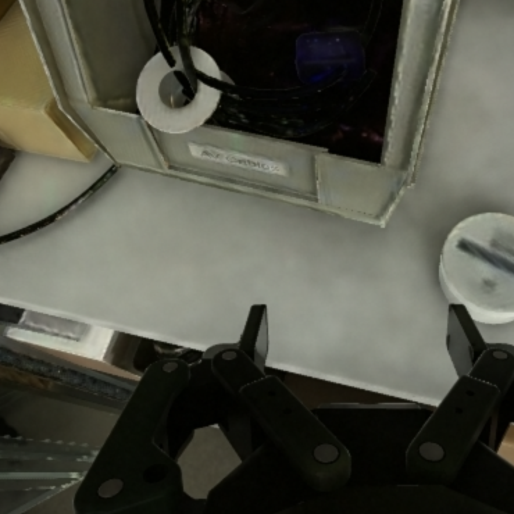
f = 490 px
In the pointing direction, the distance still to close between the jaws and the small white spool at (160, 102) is 86 millimetres.
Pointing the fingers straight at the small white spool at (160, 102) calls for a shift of 107 millimetres left and 86 millimetres up.
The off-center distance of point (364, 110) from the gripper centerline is 10 millimetres right.
